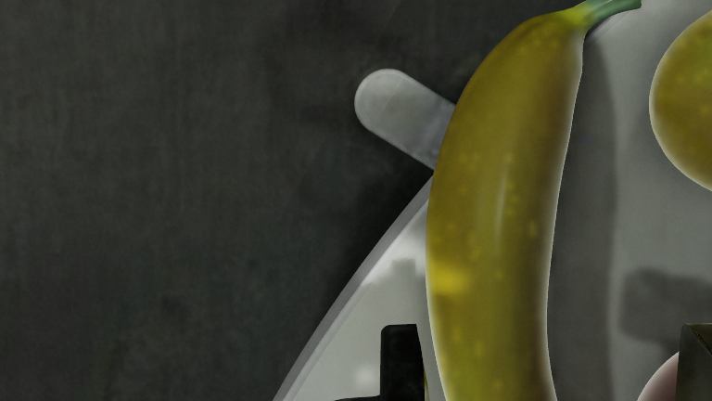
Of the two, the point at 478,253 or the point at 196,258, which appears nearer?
the point at 478,253

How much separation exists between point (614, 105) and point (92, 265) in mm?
903

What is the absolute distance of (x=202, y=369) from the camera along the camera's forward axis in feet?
3.517

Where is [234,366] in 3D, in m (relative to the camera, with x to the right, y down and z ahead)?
(-0.159, 0.215, 1.070)

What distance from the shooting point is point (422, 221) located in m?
0.253

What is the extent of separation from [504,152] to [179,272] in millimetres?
876

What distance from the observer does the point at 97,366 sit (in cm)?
107.4

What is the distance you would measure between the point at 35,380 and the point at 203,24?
0.516 meters

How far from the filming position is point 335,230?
102.3 cm

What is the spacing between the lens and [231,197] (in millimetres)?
1015

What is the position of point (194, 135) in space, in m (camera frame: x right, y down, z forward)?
(-0.196, -0.079, 0.998)

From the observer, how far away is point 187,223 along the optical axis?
1025mm

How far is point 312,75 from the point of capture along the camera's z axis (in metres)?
0.978

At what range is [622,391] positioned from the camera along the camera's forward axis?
266 millimetres

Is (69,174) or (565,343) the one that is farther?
(69,174)

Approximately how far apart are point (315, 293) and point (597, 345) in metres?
0.795

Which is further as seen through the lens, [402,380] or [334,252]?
[334,252]
